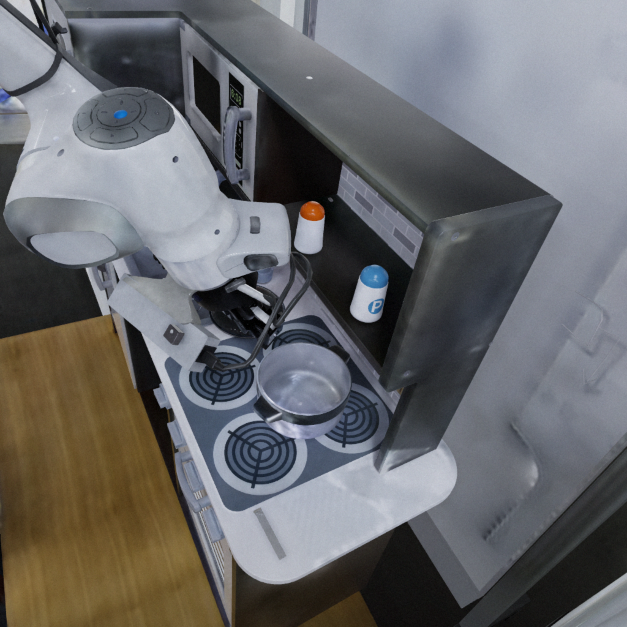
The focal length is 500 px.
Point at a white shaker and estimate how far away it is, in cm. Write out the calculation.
Pixel: (371, 300)
Endpoints: (363, 322), (377, 265)
Apparent size = sqrt((377 - 363)**2 + (322 - 265)**2) = 59 px
Physical size ~ 6.2 cm
Depth = focal length * physical size / apparent size = 500 * 6.2 / 59 = 52.5 cm
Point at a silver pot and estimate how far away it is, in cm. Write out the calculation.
Pixel: (300, 380)
Endpoints: (298, 438), (307, 342)
Apparent size = sqrt((307 - 298)**2 + (438 - 342)**2) = 96 px
Physical size ~ 13.2 cm
Depth = focal length * physical size / apparent size = 500 * 13.2 / 96 = 68.8 cm
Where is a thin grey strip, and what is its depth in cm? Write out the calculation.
Pixel: (273, 537)
Endpoints: (256, 509), (283, 559)
Apparent size = sqrt((283 - 256)**2 + (559 - 509)**2) = 57 px
Physical size ~ 6.1 cm
Depth = focal length * physical size / apparent size = 500 * 6.1 / 57 = 53.5 cm
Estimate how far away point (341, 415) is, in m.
0.66
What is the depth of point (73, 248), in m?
0.42
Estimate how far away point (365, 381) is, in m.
0.74
